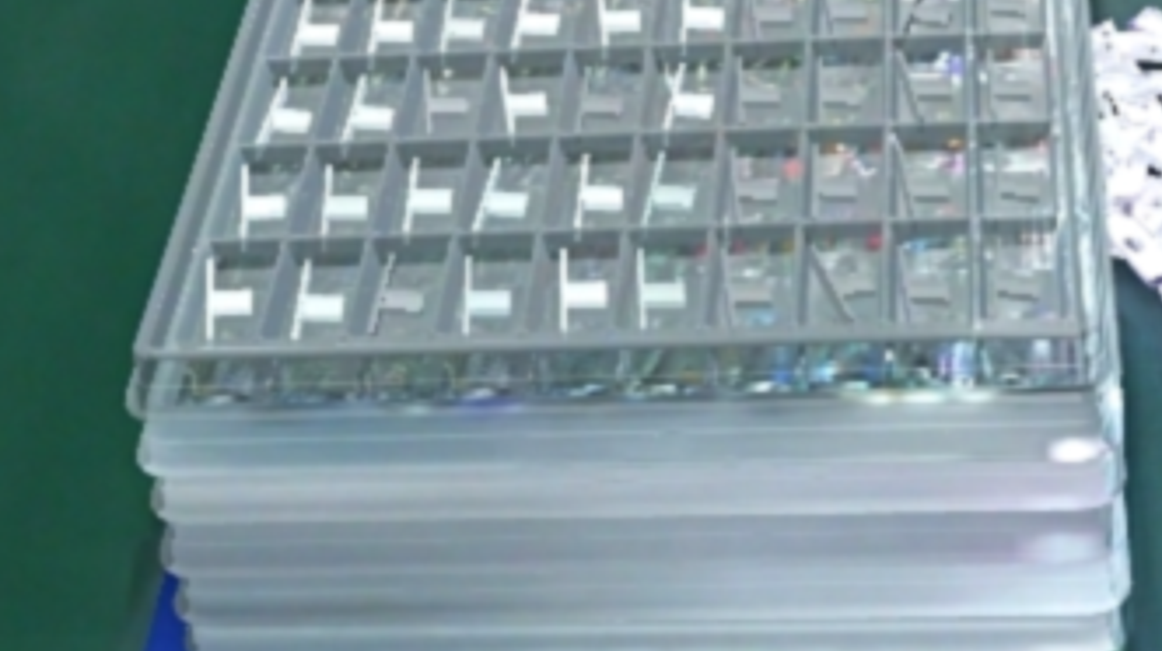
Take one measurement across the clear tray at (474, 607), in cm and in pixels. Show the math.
True size ~ 24.9 cm
Opposite edges: (178, 617), (1129, 574)
Size in pixels = sqrt((1129 - 178)**2 + (617 - 574)**2) = 952 px
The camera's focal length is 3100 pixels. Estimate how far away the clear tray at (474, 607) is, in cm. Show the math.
Distance from the camera = focal length * true size / size in pixels = 3100 * 24.9 / 952 = 81.1 cm
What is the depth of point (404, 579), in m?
0.810
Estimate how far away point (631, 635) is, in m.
0.814
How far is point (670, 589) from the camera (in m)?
0.802
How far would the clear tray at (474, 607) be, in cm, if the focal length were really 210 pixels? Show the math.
Distance from the camera = focal length * true size / size in pixels = 210 * 24.9 / 952 = 5.5 cm
